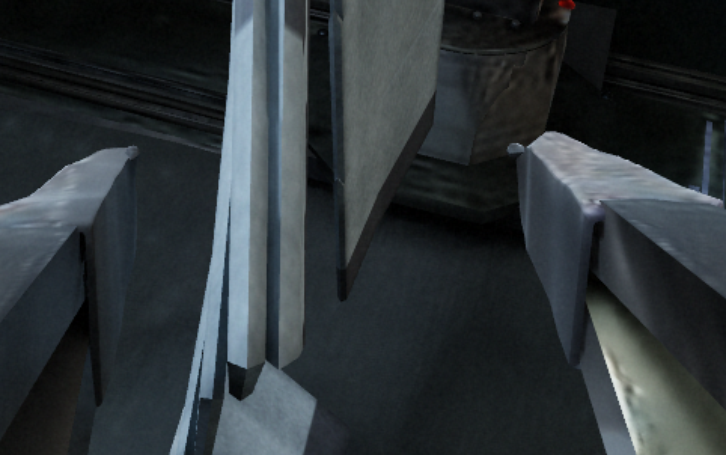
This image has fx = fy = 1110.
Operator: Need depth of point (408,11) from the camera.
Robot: 41.9 centimetres
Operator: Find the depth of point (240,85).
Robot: 12.1 centimetres
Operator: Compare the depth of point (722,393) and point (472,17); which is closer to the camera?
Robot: point (722,393)
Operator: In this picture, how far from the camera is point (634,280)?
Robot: 11.5 centimetres
